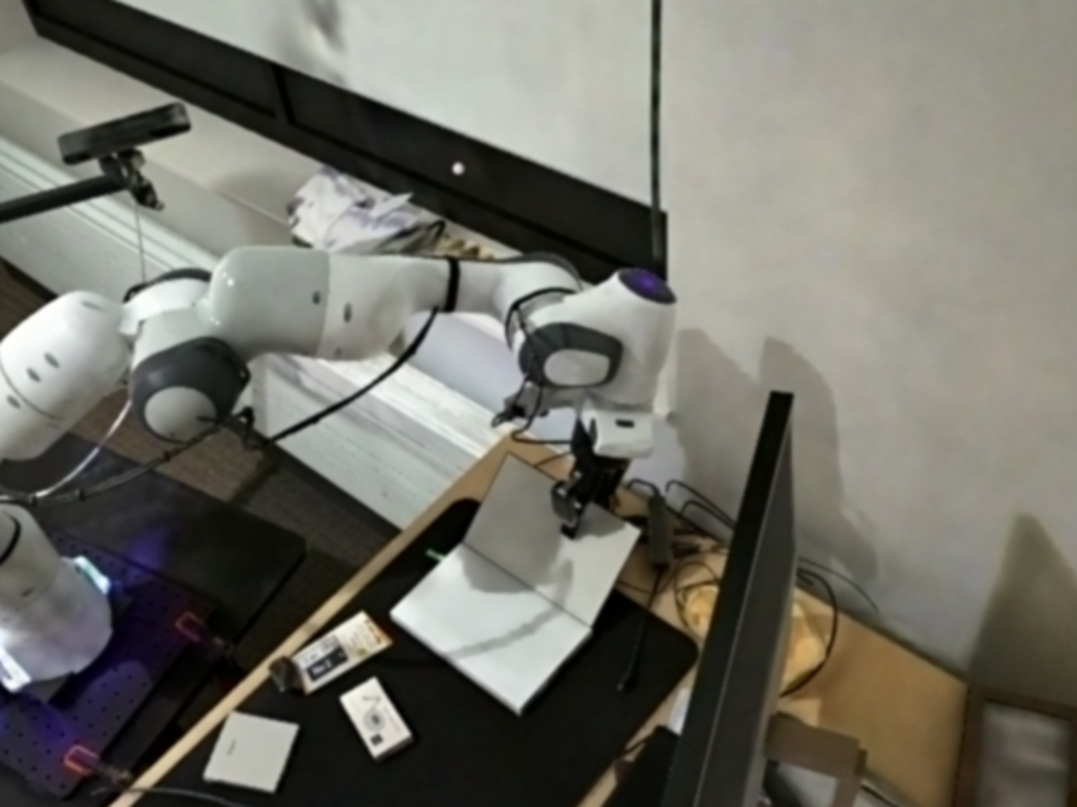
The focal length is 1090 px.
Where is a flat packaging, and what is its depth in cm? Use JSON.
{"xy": [365, 639], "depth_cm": 138.6}
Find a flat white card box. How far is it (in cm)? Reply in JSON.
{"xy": [241, 757], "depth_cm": 129.1}
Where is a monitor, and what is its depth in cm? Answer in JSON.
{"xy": [705, 763], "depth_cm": 79.6}
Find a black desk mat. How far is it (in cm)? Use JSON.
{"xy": [450, 780], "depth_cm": 124.8}
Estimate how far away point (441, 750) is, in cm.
127.4
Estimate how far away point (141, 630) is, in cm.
146.9
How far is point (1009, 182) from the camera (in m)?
0.98
